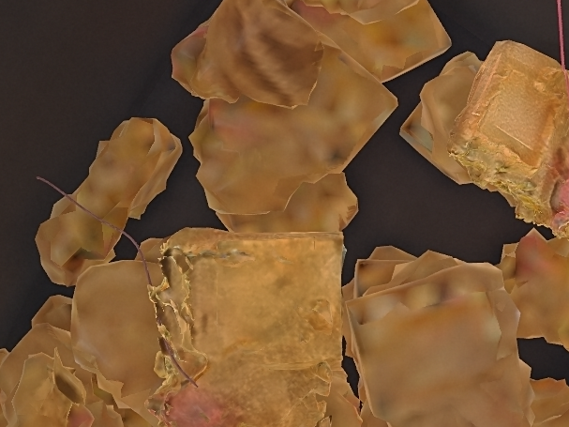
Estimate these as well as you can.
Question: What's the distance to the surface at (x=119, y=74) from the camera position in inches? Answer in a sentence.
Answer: Its depth is about 10.3 in.

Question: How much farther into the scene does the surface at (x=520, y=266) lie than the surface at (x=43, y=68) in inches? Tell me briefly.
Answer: Close to 2.7 in.

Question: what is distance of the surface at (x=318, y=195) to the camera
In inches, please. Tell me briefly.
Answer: Looks like 10.7 in.

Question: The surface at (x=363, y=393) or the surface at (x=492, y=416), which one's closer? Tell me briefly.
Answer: The surface at (x=492, y=416), by the look of it.

